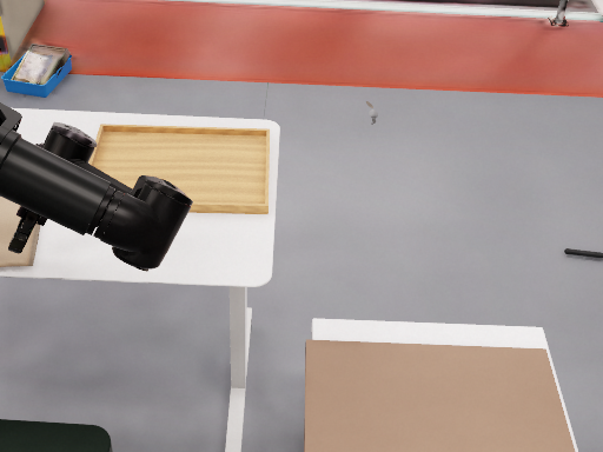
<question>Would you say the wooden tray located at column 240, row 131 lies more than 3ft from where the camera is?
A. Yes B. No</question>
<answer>A.</answer>
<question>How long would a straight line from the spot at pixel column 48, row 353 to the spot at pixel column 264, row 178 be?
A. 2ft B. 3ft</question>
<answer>B.</answer>
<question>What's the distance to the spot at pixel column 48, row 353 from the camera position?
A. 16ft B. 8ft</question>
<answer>B.</answer>
